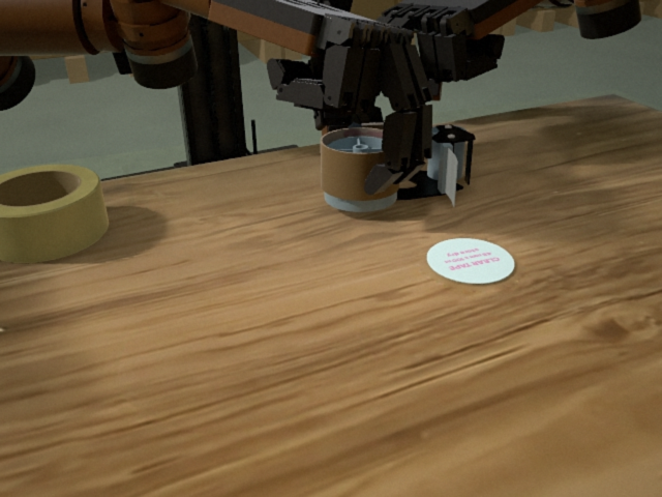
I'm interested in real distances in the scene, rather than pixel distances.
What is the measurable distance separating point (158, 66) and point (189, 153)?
31.86 inches

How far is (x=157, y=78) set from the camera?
2.456 ft

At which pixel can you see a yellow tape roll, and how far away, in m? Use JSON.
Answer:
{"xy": [58, 216], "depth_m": 0.568}

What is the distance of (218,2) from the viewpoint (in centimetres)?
56.6

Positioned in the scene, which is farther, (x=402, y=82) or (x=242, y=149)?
(x=242, y=149)

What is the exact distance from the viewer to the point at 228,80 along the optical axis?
4.997 ft

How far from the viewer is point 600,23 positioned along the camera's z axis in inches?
33.35

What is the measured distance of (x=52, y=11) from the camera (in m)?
0.699

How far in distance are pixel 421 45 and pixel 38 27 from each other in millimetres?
419

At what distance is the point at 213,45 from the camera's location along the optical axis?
1472 millimetres

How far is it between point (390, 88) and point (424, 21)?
0.576ft

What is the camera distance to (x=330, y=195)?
641 mm

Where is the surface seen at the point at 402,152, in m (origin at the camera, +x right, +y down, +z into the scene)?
(0.064, -0.086, 0.581)

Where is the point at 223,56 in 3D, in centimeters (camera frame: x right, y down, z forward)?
(-24.7, -44.3, 149.4)

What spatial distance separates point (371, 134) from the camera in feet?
2.220

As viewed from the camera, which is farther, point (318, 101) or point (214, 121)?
point (214, 121)

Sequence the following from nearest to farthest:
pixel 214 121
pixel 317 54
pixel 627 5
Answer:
pixel 317 54, pixel 627 5, pixel 214 121

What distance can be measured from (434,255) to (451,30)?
25.2 centimetres
